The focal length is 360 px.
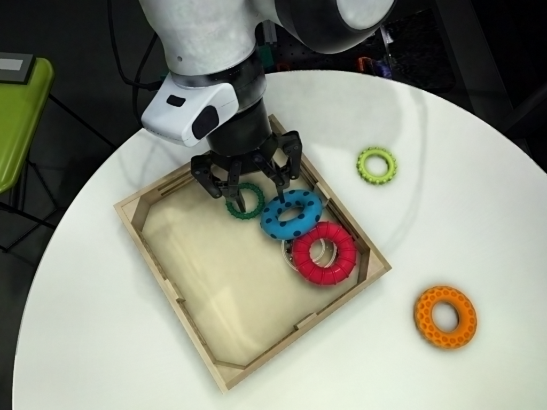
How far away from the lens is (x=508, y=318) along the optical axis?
54.5 cm

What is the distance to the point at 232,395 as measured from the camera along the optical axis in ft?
1.633

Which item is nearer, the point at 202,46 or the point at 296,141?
the point at 202,46

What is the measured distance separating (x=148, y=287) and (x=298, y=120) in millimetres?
372

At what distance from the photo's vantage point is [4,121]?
97.1 cm

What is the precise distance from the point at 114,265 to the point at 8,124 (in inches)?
27.69

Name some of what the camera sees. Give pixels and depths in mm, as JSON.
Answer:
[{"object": "light green ring", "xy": [365, 155], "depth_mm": 612}, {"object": "lime green chair", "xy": [18, 120], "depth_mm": 975}, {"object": "orange ring", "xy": [443, 338], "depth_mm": 512}, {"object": "red toy", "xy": [341, 235], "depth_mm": 523}, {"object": "dark green ring", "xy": [259, 209], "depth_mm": 572}]

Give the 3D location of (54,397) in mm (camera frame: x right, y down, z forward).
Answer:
(-297, 261, 489)

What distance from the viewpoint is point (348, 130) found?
0.639 meters

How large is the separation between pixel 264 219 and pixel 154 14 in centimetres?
31.3

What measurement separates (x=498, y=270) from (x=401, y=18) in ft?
2.088

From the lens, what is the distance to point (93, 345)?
1.678ft

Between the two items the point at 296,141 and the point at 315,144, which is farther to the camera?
the point at 315,144

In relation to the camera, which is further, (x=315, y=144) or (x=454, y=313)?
(x=315, y=144)

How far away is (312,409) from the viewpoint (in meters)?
0.496

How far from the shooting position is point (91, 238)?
0.560m

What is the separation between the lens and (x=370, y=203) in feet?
1.957

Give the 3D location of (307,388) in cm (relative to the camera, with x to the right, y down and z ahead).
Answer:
(4.7, 25.7, 50.4)
